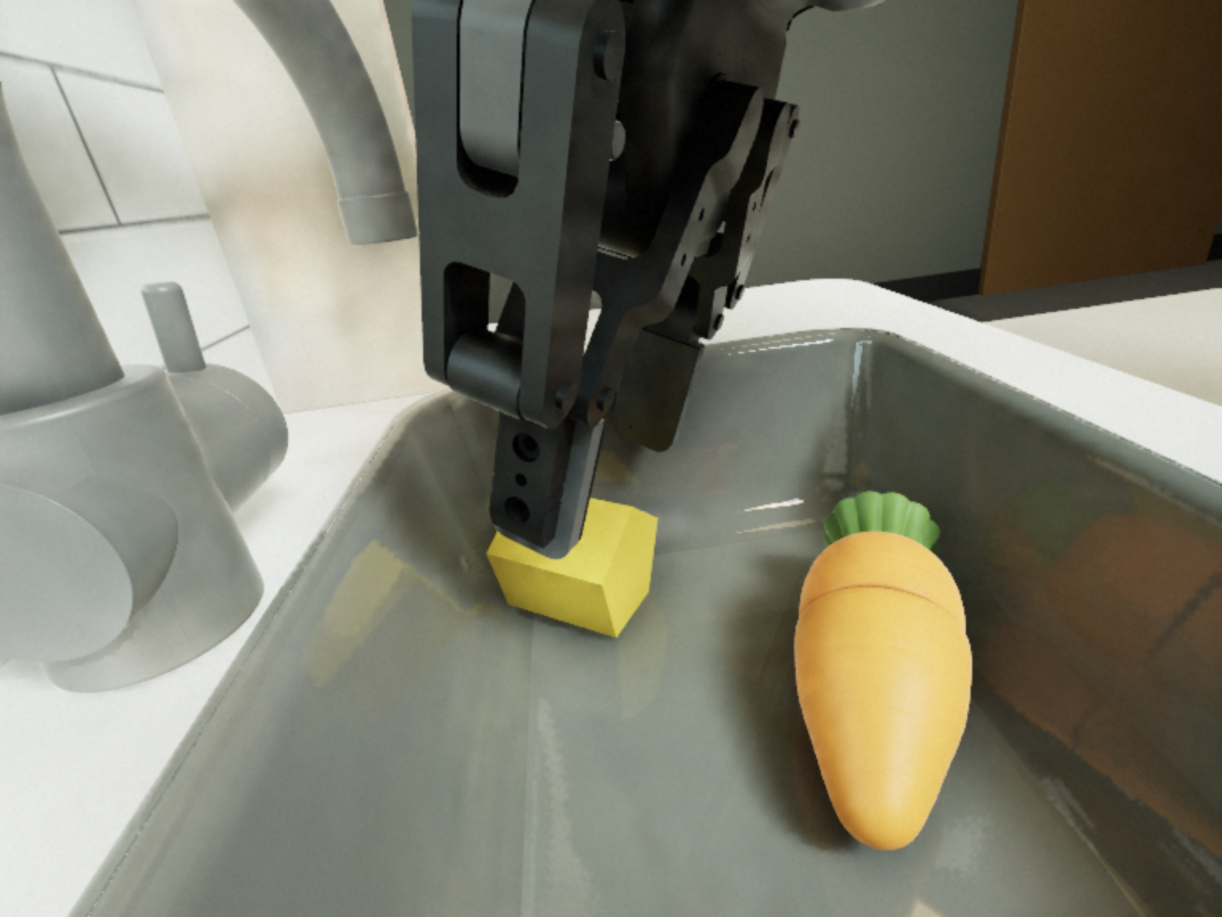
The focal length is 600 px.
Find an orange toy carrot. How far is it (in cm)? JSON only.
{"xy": [879, 747], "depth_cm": 11.2}
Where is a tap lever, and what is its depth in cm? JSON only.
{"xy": [159, 311], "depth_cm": 12.5}
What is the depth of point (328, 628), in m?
0.113
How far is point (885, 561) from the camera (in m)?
0.140
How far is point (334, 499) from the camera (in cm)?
16.1
